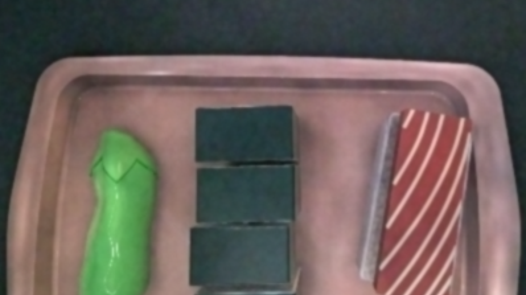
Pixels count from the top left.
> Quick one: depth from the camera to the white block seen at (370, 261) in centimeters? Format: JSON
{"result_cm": 16.2}
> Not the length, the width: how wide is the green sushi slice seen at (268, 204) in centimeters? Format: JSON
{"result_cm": 2.1}
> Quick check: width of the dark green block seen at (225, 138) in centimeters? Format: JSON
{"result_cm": 2.1}
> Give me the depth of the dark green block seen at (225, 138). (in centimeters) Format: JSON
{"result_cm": 15.3}
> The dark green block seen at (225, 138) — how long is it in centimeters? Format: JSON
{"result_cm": 4.4}
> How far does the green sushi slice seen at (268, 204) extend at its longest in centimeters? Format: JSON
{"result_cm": 4.2}
